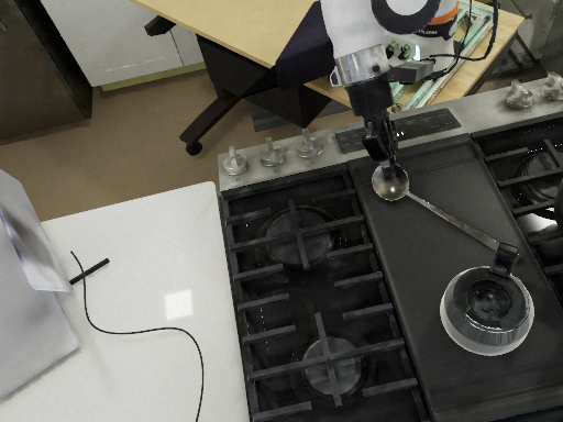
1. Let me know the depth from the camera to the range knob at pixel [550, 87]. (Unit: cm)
104.6
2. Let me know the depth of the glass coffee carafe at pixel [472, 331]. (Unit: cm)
71.4
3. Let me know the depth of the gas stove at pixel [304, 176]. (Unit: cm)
99.2
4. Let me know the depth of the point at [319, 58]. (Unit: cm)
133.0
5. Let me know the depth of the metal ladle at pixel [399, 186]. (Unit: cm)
92.7
